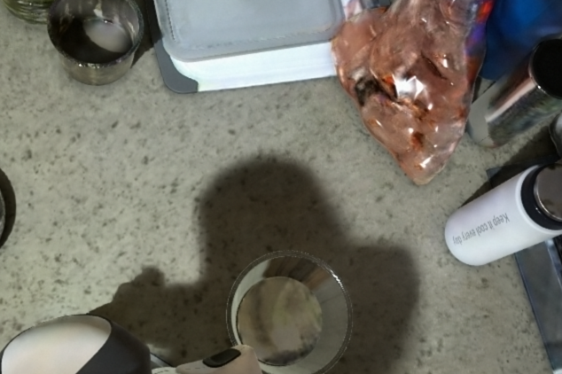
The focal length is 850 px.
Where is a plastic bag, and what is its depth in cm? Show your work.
Location: (422, 95)
Opposite edges: (345, 25), (483, 61)
Span in pixels = sqrt((483 - 345)^2 + (61 - 25)^2) = 143 px
Actual span ≈ 17.8 cm
Depth = focal length * actual span / span in pixels = 850 * 17.8 / 143 = 105.8 cm
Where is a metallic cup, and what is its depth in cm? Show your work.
Location: (113, 21)
Opposite edges: (56, 49), (141, 13)
Span in pixels = sqrt((141 - 56)^2 + (49 - 13)^2) = 92 px
Actual span ≈ 10.2 cm
Depth = focal length * actual span / span in pixels = 850 * 10.2 / 92 = 94.2 cm
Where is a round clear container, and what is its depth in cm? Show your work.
Location: (270, 291)
Opposite edges: (244, 269), (336, 361)
Span in pixels = sqrt((336 - 244)^2 + (361 - 269)^2) = 130 px
Actual span ≈ 13.4 cm
Depth = focal length * actual span / span in pixels = 850 * 13.4 / 130 = 87.6 cm
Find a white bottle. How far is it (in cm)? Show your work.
Location: (474, 229)
Opposite edges: (488, 191), (521, 249)
Span in pixels = sqrt((521 - 488)^2 + (249 - 191)^2) = 67 px
Actual span ≈ 7.0 cm
Depth = focal length * actual span / span in pixels = 850 * 7.0 / 67 = 88.8 cm
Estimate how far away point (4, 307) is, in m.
0.91
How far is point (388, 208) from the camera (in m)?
1.02
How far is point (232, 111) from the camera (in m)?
1.02
